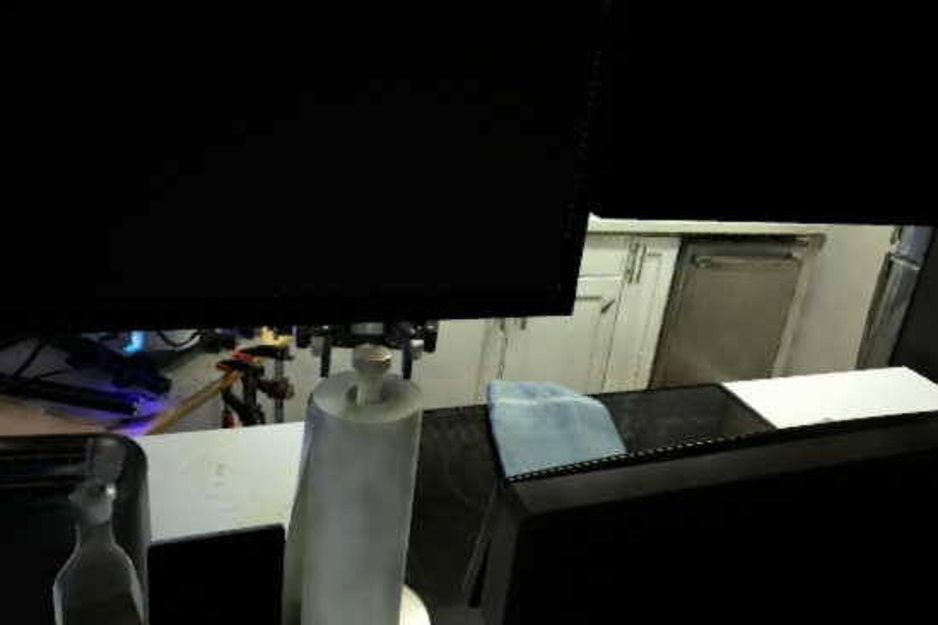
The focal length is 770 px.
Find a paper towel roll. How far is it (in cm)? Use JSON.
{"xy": [369, 364], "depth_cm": 69.3}
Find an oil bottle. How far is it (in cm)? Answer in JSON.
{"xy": [117, 591], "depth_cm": 61.2}
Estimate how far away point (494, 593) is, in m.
0.670
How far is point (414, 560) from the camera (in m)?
0.948
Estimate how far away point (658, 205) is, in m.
0.522
